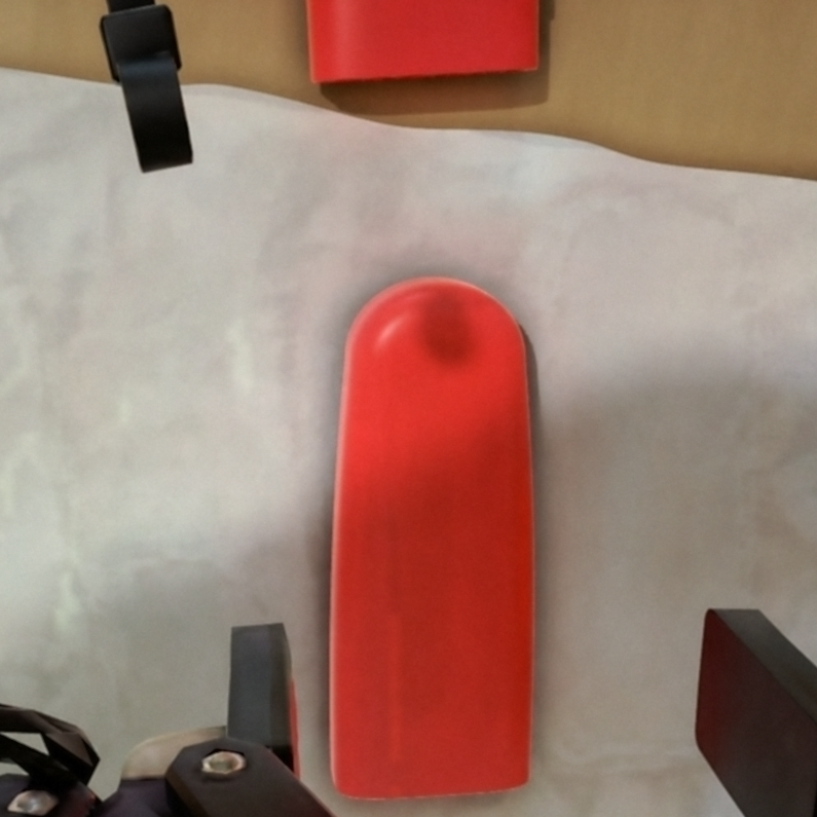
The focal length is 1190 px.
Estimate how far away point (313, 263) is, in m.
0.231
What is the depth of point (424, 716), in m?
0.242
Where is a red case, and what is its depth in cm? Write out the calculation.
Position in the image: (414, 662)
Edges: (432, 277), (432, 796)
Apparent size = 796 - 277 = 519 px
Actual size ≈ 10.6 cm
Depth = focal length × actual size / apparent size = 1190 × 10.6 / 519 = 24.3 cm
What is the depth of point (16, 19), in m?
0.215
